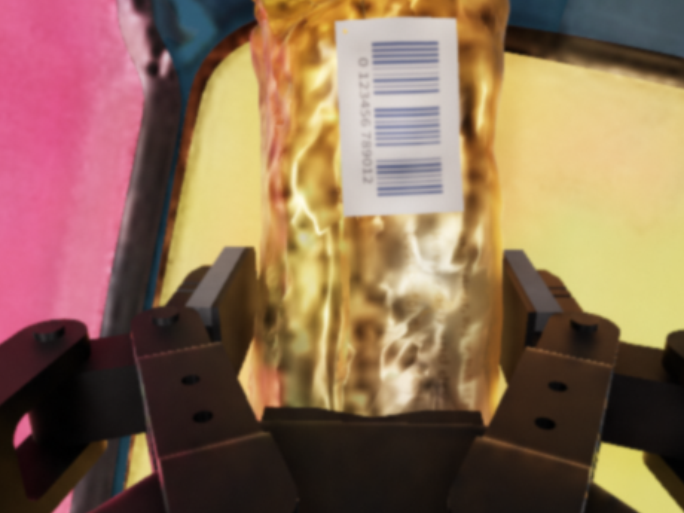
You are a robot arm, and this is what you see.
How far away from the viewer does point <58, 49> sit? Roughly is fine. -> 0.21 m
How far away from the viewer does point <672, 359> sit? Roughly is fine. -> 0.10 m
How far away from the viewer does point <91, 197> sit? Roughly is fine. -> 0.22 m
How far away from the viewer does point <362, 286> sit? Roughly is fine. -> 0.13 m
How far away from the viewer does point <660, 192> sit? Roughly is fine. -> 0.21 m
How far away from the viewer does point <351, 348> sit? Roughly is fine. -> 0.13 m
